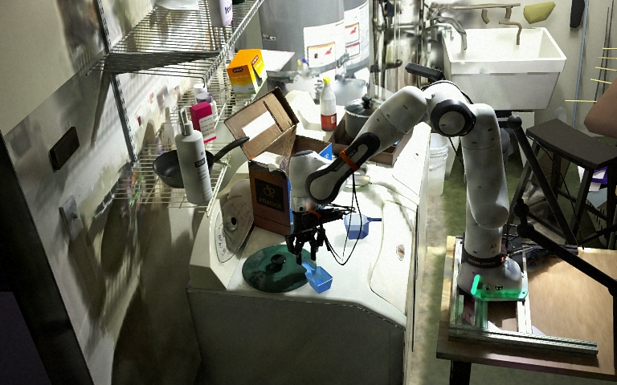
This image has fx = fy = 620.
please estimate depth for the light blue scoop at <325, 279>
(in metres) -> 1.95 meters
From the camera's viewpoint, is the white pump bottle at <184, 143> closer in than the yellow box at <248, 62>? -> yes
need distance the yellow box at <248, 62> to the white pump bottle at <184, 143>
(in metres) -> 0.78 meters
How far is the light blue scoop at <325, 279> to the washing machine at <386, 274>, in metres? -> 0.22 meters
